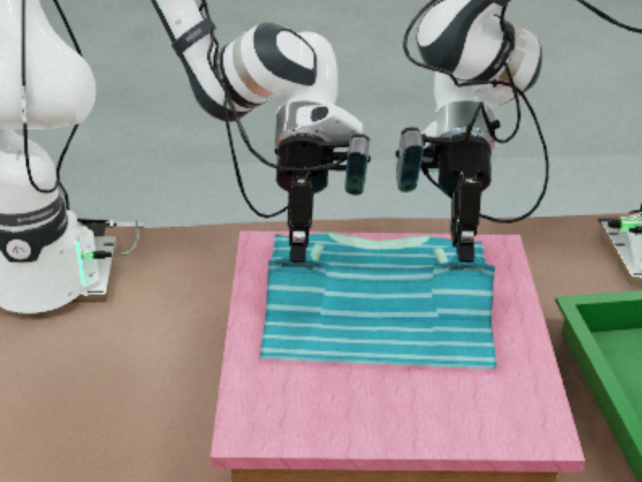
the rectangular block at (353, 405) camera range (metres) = 1.1
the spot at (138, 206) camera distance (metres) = 3.0
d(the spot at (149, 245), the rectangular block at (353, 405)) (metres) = 0.6
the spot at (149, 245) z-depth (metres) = 1.6
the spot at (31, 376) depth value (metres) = 1.3
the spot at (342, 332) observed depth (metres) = 1.2
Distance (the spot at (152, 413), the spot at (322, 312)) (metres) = 0.3
